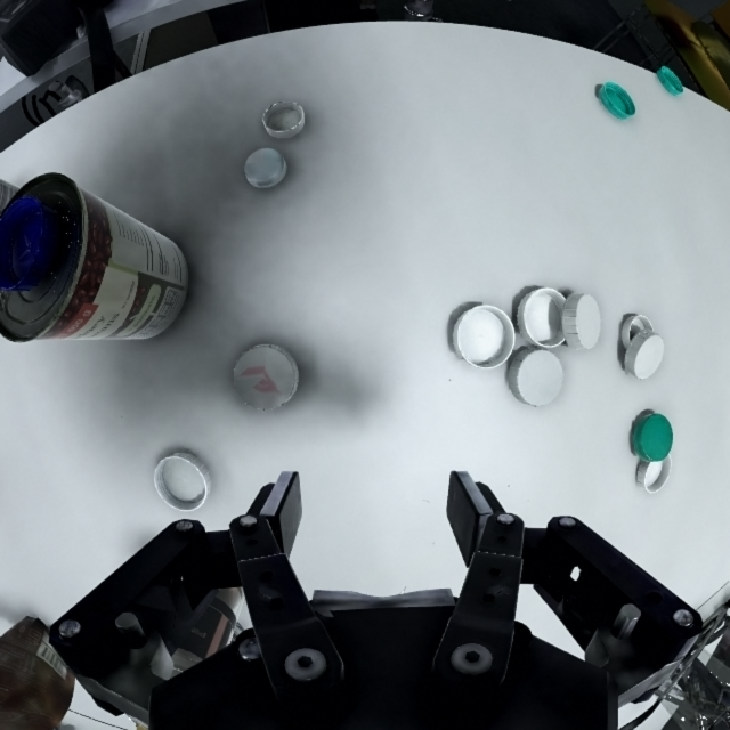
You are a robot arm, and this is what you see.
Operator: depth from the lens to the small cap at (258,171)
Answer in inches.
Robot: 7.8 in.
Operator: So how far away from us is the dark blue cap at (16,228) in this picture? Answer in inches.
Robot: 3.8 in.
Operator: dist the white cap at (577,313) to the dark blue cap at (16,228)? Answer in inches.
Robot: 12.4 in.
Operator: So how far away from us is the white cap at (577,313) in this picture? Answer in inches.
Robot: 8.0 in.
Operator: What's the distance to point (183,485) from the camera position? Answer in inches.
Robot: 8.5 in.
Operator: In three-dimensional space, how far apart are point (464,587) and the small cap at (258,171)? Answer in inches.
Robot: 9.2 in.
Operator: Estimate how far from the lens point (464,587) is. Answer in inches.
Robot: 2.4 in.
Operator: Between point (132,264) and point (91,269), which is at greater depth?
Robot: Point (132,264).
